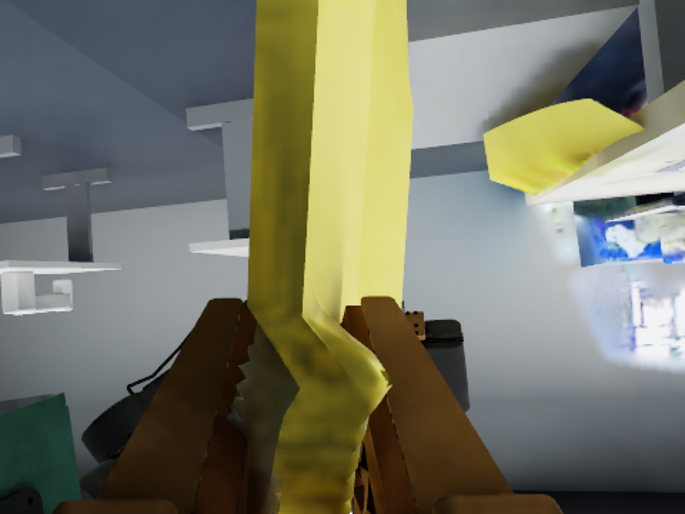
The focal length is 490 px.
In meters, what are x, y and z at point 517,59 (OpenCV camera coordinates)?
(0.225, -0.256, 0.661)

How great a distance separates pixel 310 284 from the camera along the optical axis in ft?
0.115

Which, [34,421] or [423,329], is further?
[423,329]

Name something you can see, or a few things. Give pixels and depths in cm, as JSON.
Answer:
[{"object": "yellow sheet", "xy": [541, 160], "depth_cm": 86.7}]

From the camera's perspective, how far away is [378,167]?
0.157 m

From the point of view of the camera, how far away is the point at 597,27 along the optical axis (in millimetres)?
595

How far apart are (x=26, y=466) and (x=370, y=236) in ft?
0.920

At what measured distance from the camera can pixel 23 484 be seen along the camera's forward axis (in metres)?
0.283

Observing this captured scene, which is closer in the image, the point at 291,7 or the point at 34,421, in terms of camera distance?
the point at 291,7

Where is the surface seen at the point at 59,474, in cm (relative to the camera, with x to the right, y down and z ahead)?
(-18.9, 14.5, 31.3)

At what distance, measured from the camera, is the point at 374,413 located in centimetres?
4.3

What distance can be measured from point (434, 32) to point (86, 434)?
610mm

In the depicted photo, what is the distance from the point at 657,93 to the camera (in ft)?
3.172

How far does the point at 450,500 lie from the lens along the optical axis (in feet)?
0.095

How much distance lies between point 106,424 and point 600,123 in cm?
69.7

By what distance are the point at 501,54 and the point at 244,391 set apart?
27.19 inches

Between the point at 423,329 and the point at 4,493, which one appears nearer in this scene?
the point at 4,493

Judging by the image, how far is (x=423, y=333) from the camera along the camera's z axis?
483 mm
